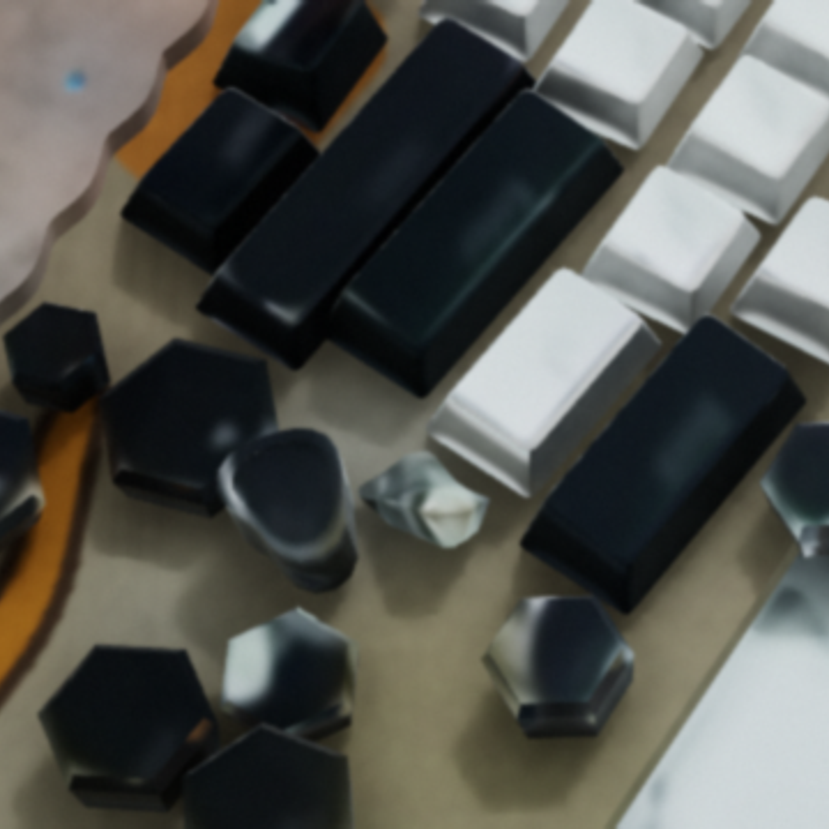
the black keycap at (662,457) long side: 35 millimetres
camera depth of the black keycap at (662,457): 492 millimetres
the black keycap at (662,457) width (real): 17 millimetres
